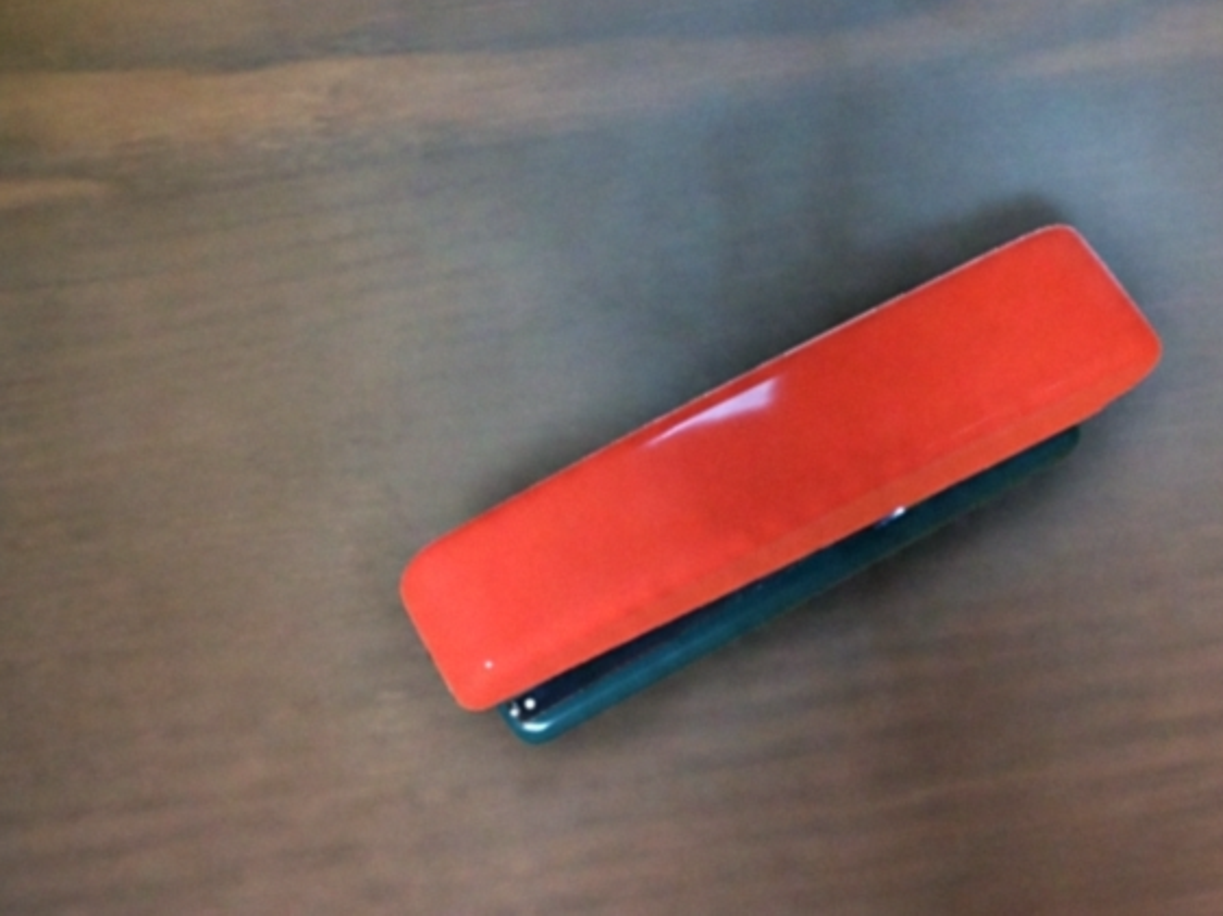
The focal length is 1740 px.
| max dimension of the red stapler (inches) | 4.0 |
